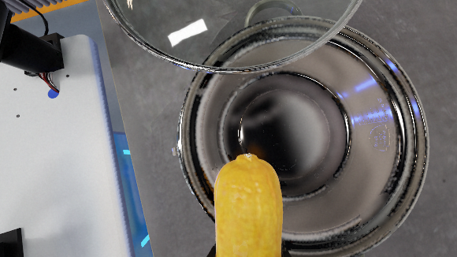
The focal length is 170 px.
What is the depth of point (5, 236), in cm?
26.3
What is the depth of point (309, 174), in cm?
24.4
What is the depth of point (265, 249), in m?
0.085
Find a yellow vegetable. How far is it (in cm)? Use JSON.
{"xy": [248, 220], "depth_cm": 8.4}
